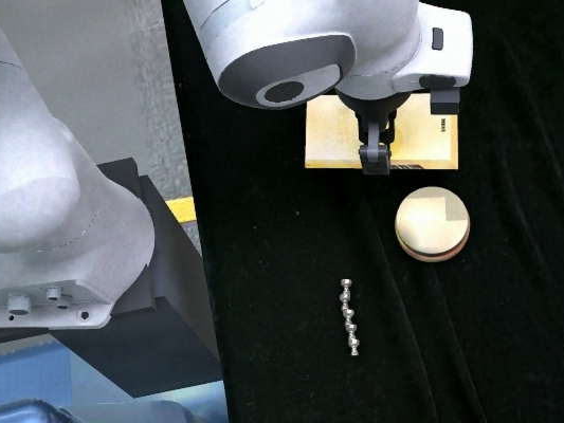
Estimate how far from the lens the surface at (x=153, y=190) is.
A. 284.9 cm
B. 1352.8 cm
C. 130.8 cm
D. 620.9 cm
-> C.
Estimate how far from the lens the round container @ (x=420, y=257) is.
A. 775.1 cm
B. 119.6 cm
C. 222.9 cm
D. 415.7 cm
-> B.
Estimate how far from the lens the knobbly rod @ (x=351, y=328) is.
A. 118.4 cm
B. 80.8 cm
-> A.
